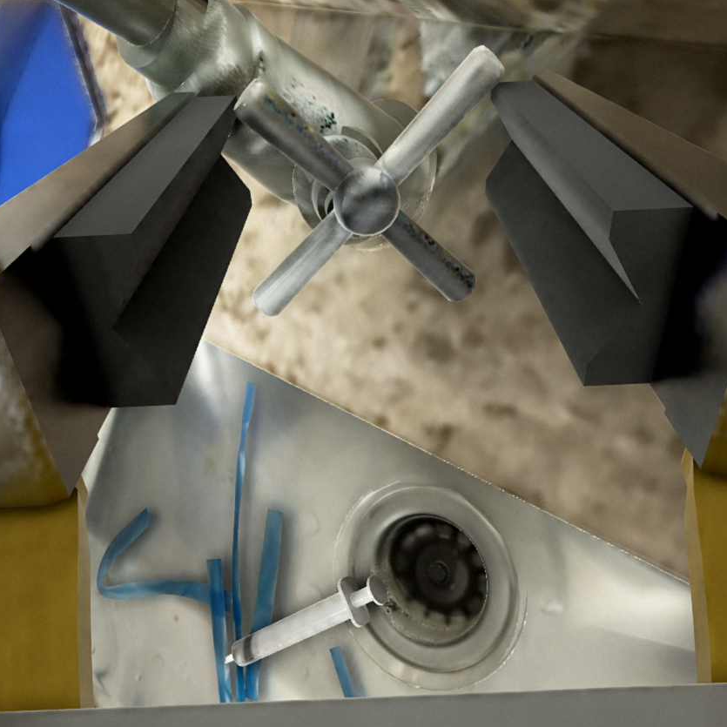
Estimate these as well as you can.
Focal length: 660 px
| 3D distance between the spot at (582, 631) and the blue strip at (273, 551) | 18 centimeters |
| distance from the spot at (580, 2) to the syringe at (313, 615) | 32 centimeters |
| the syringe at (313, 615) camera depth | 36 centimeters |
| the blue strip at (273, 551) farther than the spot at (279, 349) by | 19 centimeters |
| farthest of the spot at (472, 164) and the spot at (390, 622) | The spot at (390, 622) |
